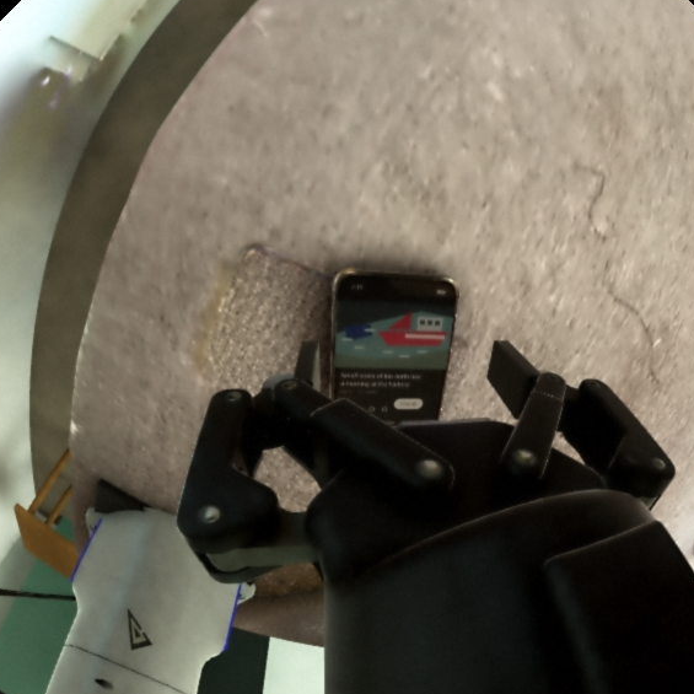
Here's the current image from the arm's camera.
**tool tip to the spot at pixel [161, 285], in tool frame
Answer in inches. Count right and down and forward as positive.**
-5.6, -1.2, 1.2

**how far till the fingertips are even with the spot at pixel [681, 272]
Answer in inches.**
1.8

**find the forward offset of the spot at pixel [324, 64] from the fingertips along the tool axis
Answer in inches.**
1.9

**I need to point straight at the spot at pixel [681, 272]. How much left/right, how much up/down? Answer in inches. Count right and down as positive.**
10.9, -2.1

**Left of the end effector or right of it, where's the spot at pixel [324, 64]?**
left

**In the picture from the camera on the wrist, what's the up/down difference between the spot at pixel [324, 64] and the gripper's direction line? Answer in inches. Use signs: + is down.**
-6.2

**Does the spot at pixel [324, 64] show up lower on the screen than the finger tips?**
no

